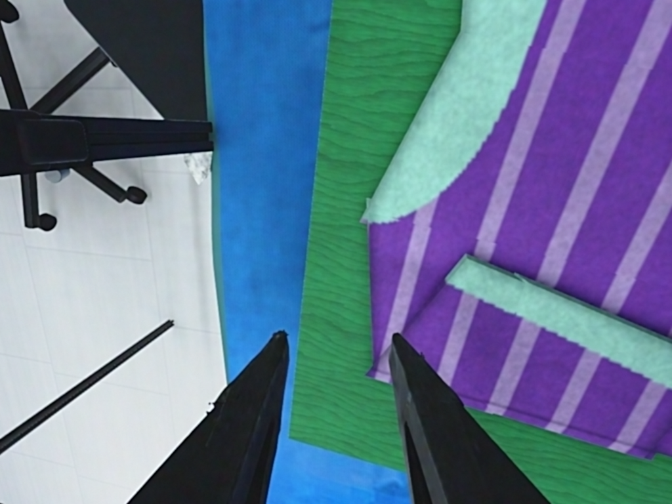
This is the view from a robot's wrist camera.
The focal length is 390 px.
Of the point at <77, 282> and the point at <198, 493>, the one in front from the camera's view is the point at <198, 493>.
The straight-line distance between the point at <557, 35> and the point at <626, 492> is 7.9 in.
Between the point at <136, 386> and the point at <198, 493>, the distance is 61.1 in.
The camera depth at the point at <626, 492> is 7.1 in.
The actual distance between the point at <140, 130> and the point at <359, 147> is close to 4.7 in.
Checking the point at <140, 130> against the point at <136, 386>, the farther from the camera turns out to be the point at <136, 386>.
The camera sees the point at <359, 147> at a depth of 6.4 in.
